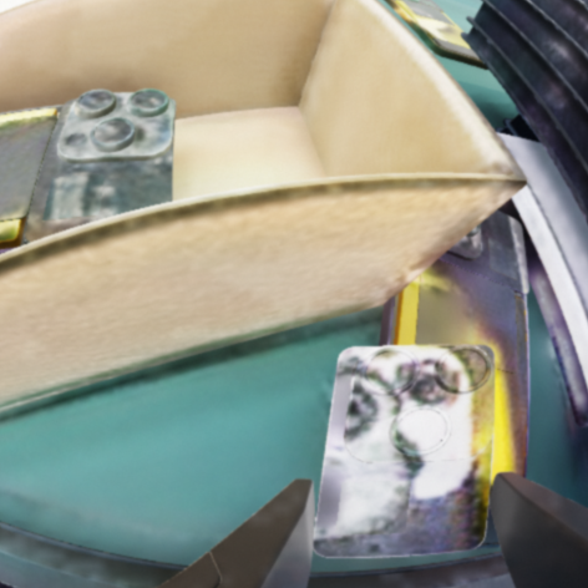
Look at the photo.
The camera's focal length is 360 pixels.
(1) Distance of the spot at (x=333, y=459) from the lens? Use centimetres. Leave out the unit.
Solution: 8.3
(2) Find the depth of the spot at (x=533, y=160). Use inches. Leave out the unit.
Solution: 6.2
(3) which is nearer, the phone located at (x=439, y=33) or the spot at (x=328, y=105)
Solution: spot at (x=328, y=105)
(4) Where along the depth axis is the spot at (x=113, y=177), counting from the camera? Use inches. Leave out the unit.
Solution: 4.0
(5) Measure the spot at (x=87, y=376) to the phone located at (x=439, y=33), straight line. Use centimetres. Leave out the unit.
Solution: 36.6
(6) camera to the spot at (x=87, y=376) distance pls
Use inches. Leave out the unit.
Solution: 3.9
